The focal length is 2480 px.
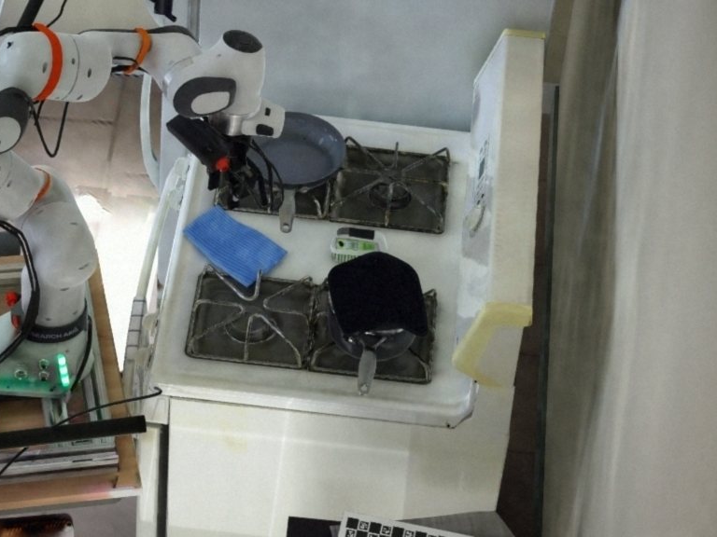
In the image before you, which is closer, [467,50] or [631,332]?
[631,332]

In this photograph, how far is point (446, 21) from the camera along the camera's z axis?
4.743m

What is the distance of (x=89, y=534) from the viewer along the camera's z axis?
17.259ft

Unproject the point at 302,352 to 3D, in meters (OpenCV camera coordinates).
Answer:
(-0.100, 0.152, 4.447)

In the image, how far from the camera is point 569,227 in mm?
5438

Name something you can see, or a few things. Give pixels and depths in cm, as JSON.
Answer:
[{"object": "blue fabric", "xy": [252, 246], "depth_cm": 461.7}, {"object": "black cloth mitt", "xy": [376, 275], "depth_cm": 433.7}, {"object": "stove burner", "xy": [442, 227], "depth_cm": 468.1}]

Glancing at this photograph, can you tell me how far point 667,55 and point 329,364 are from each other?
958mm

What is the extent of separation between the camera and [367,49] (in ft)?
15.770

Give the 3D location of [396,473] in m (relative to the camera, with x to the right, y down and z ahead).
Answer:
(0.068, 0.369, 4.463)

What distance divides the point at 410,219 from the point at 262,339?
44.1cm

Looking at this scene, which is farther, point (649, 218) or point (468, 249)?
point (468, 249)

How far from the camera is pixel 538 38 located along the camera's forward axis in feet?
15.380

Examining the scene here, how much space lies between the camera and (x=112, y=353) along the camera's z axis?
4.549 metres

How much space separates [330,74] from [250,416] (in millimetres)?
807

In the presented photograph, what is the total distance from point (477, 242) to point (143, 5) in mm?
2065

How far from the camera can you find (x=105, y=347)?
4.560m

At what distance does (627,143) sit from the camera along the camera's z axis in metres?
4.312

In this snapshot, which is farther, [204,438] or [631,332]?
[204,438]
